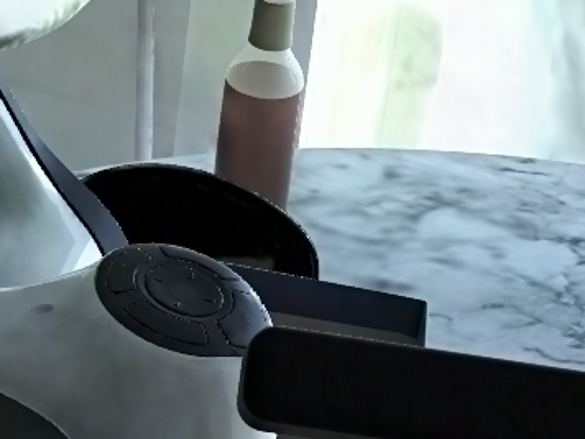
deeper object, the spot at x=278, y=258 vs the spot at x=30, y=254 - the spot at x=278, y=258
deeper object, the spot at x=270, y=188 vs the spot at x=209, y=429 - the spot at x=270, y=188
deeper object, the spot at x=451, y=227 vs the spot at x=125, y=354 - the spot at x=451, y=227
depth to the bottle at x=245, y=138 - 258 cm
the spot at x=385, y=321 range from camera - 234 cm
